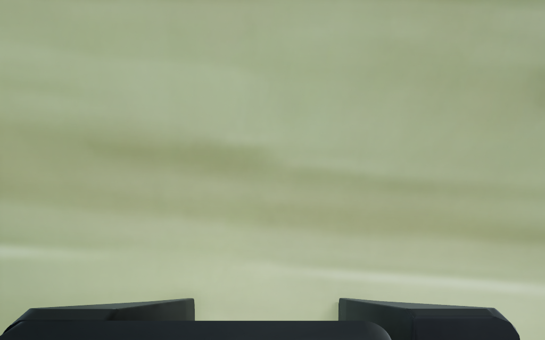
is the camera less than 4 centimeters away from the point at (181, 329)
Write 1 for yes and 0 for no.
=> 0
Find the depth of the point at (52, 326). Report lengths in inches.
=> 3.4 inches
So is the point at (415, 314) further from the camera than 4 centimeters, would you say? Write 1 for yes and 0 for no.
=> 1
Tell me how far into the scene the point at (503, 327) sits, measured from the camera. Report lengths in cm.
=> 9.0 centimeters
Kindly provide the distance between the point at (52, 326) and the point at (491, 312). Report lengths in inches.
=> 3.2 inches
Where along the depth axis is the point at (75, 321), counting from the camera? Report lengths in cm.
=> 8.8 centimeters
